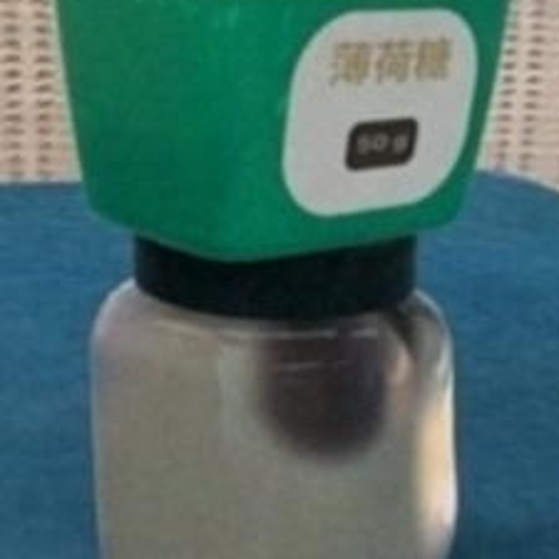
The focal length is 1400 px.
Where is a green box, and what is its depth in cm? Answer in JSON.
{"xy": [326, 28], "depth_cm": 26.8}
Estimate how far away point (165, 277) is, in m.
0.303
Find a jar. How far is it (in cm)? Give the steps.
Location: (269, 530)
Edge pixels: (94, 467), (454, 467)
Size in pixels = 454 - 94 = 360 px
Real size ≈ 8.6 cm
Distance = focal length · real size / size in pixels = 1400 · 8.6 / 360 = 33.4 cm
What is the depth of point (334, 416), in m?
0.299
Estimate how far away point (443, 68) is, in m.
0.293
